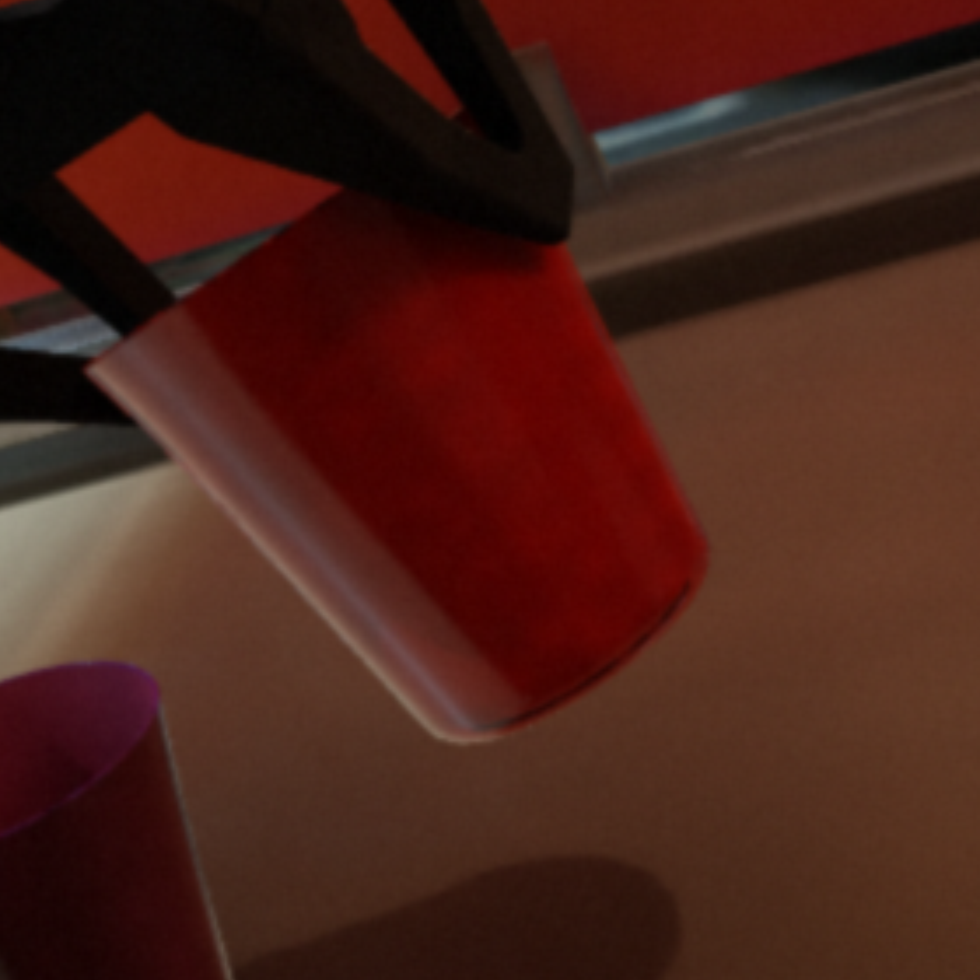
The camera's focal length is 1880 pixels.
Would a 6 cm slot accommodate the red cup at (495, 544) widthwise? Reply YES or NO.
NO
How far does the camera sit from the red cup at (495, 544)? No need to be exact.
27 cm, roughly.
